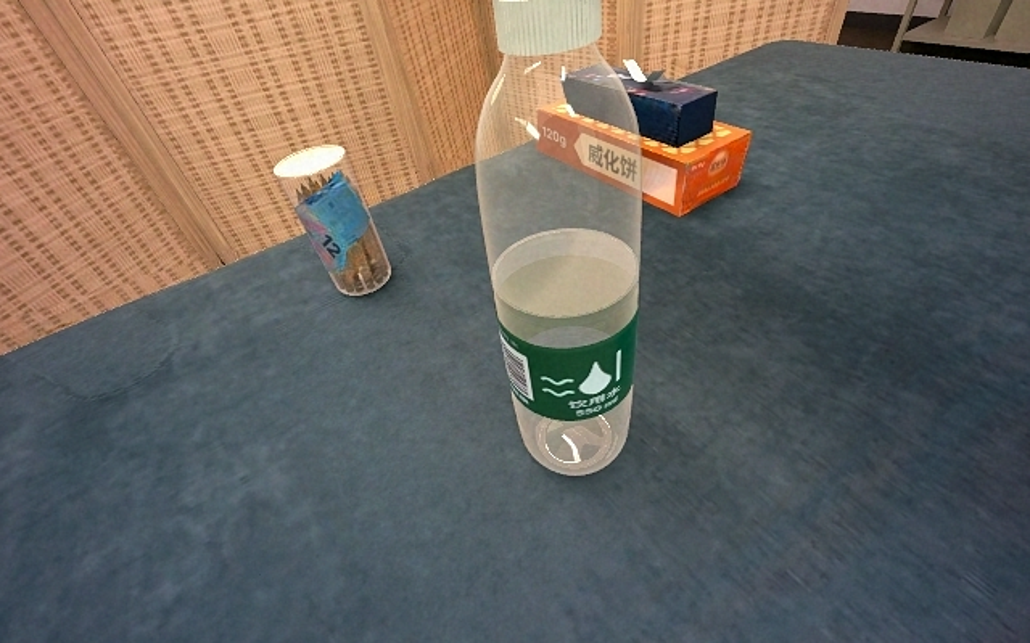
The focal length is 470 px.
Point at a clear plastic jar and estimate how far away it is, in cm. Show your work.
Position in the image: (358, 261)
Endpoints: (314, 247), (374, 223)
Apparent span = √((374 - 314)² + (247 - 223)²) = 65 px
True span ≈ 5.3 cm
Depth = focal length · true span / apparent span = 470 · 5.3 / 65 = 38.3 cm
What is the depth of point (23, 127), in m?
0.737
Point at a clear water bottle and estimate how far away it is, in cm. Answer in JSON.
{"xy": [581, 121], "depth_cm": 13.5}
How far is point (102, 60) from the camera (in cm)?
79.9
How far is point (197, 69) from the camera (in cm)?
85.0
